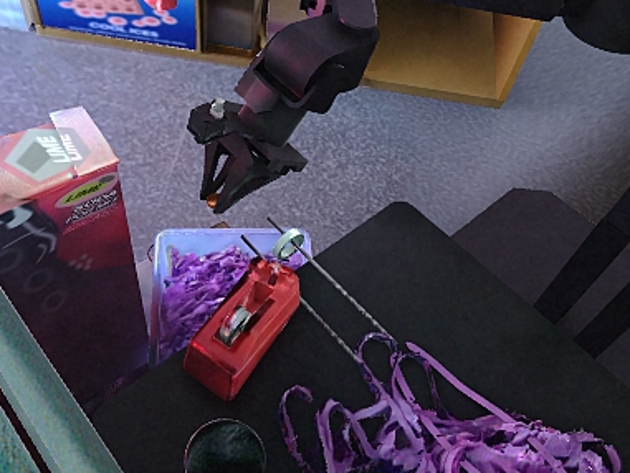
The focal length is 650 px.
> What is the distance between the red tape dispenser at x=238, y=359 and the translucent plastic bin at x=207, y=245, measured point to point, in m?
Around 0.626 meters, point to point.
> Guess how far the translucent plastic bin at x=207, y=245 is from the lens. (in m)
Roughly 1.252 meters.
> is the spot at x=93, y=351 more distant from the lens than the red tape dispenser at x=238, y=359
yes
> Which one is closer to the lens, the spot at x=437, y=230 or the spot at x=402, y=42, in this image?
The nearer one is the spot at x=437, y=230.
